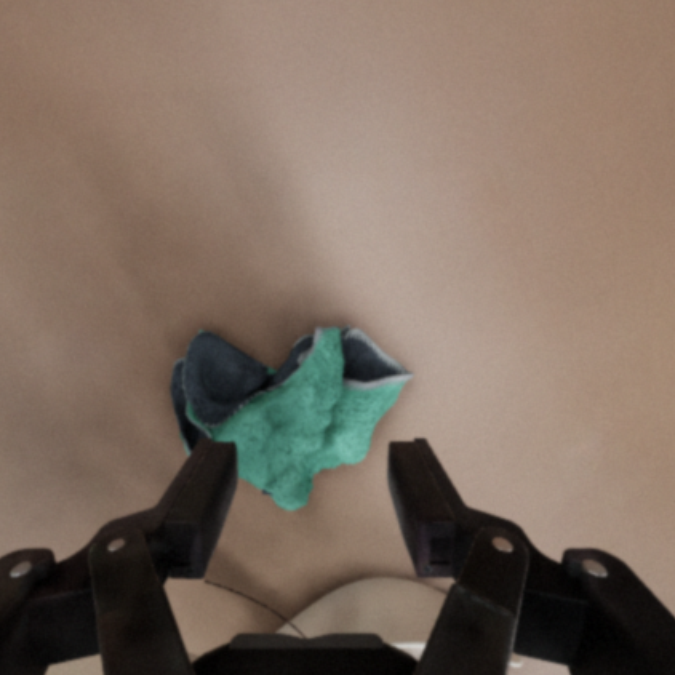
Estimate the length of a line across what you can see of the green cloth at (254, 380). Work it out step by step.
Real size: about 13.9 cm
Edges: (190, 342), (369, 448)
Size in pixels = sqrt((369 - 190)^2 + (448 - 342)^2) = 208 px
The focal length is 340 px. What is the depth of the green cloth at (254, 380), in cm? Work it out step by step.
Depth = focal length * real size / size in pixels = 340 * 13.9 / 208 = 22.7 cm
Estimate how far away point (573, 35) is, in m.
0.193
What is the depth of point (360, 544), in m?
0.272
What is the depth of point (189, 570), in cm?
10.1
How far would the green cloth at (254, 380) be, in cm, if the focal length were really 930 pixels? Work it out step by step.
Depth = focal length * real size / size in pixels = 930 * 13.9 / 208 = 62.1 cm
